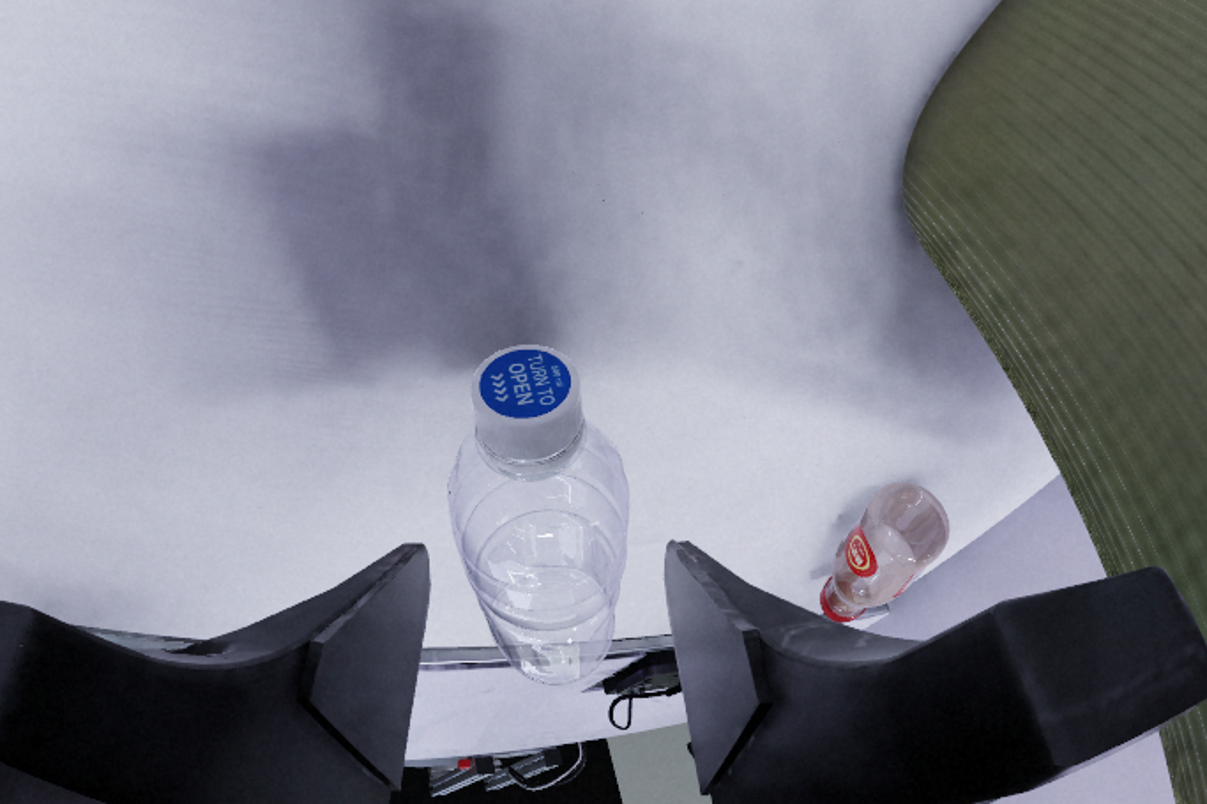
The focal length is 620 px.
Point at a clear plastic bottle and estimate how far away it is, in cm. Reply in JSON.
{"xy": [513, 536], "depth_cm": 18.3}
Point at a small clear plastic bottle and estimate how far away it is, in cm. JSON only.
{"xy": [888, 553], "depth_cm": 33.4}
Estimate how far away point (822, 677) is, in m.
0.06
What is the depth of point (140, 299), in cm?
14.8
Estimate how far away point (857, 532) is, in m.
0.36
